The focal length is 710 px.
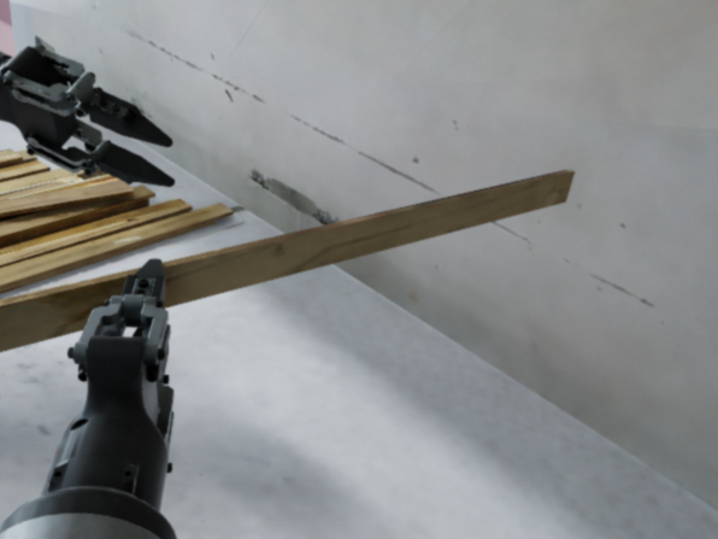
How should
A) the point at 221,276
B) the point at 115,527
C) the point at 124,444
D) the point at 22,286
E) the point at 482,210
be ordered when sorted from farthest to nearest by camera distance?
the point at 22,286 > the point at 482,210 > the point at 221,276 > the point at 124,444 > the point at 115,527

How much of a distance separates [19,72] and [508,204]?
0.382 metres

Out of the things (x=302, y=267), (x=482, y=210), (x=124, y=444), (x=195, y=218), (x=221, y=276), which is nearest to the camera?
(x=124, y=444)

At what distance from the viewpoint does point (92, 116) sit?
1.686 feet

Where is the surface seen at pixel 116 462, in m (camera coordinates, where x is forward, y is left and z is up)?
(0.292, 0.099, -0.079)

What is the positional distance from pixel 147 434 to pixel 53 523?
6.7 centimetres

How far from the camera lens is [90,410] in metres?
0.317

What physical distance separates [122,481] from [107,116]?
30.7 centimetres

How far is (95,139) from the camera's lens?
573 mm

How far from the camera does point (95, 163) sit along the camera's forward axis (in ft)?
1.846

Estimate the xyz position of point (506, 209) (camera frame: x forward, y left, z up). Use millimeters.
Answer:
(593, -124, 51)

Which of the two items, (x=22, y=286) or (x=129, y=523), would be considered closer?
(x=129, y=523)

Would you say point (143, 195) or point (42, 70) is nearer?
point (42, 70)

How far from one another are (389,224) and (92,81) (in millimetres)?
235

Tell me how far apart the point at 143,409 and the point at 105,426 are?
0.065 ft

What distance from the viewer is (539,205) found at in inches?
24.28

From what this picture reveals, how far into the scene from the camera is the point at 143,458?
305mm

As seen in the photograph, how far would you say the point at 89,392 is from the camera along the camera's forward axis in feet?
1.049

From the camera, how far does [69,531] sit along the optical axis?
25.0cm

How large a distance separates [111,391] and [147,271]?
0.367ft

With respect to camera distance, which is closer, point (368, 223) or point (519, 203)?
point (368, 223)

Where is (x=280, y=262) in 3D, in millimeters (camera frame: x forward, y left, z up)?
(482, 53, 5)

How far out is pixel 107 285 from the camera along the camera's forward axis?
41.6cm
